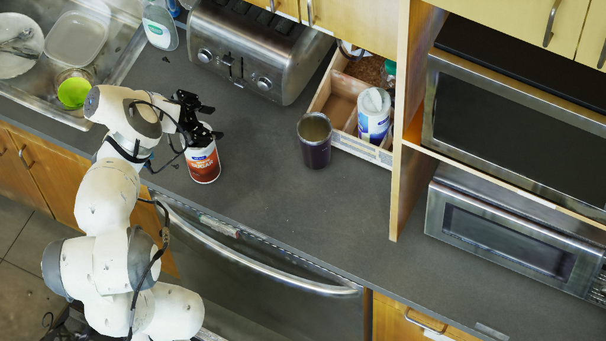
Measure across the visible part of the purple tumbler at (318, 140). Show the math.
Actual span ≈ 7.7 cm
Edges: (298, 140), (331, 140)
Apparent span = 331 − 298 = 33 px
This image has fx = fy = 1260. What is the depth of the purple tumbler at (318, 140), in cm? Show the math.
Distance = focal length × actual span ÷ apparent span = 1260 × 7.7 ÷ 33 = 294.0 cm
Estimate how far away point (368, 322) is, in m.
3.266
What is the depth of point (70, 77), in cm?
336.2
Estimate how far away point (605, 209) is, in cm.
232.5
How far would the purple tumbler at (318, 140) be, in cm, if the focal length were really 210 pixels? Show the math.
Distance = focal length × actual span ÷ apparent span = 210 × 7.7 ÷ 33 = 49.0 cm
